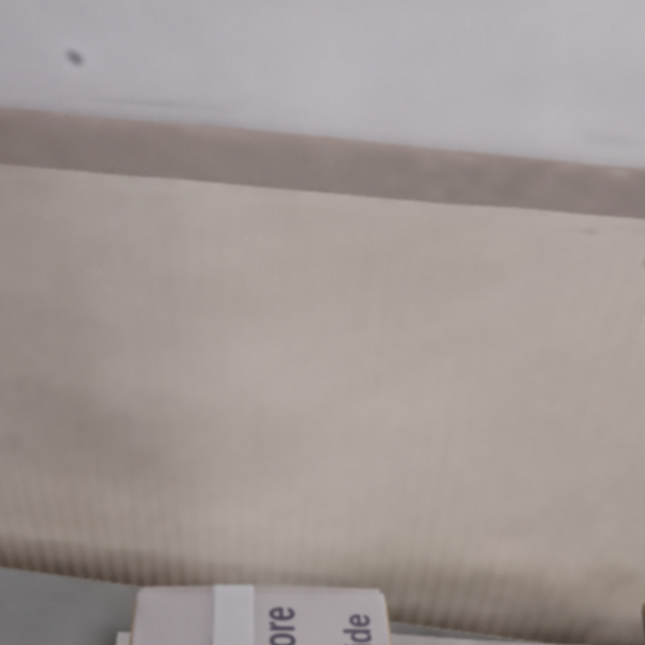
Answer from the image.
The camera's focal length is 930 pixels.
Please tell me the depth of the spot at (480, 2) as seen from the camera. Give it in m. 0.23 metres
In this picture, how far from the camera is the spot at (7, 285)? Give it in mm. 290 millimetres
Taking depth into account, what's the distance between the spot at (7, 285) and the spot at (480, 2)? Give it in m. 0.17 metres
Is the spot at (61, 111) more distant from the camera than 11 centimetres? yes
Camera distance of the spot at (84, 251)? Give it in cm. 28 centimetres
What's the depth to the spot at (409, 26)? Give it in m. 0.24 metres
